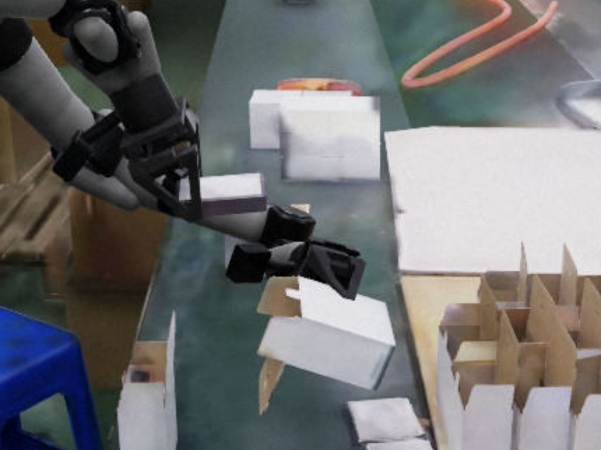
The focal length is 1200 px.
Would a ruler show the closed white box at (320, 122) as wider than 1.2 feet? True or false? false
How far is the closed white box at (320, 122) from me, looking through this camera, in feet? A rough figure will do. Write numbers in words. eight feet
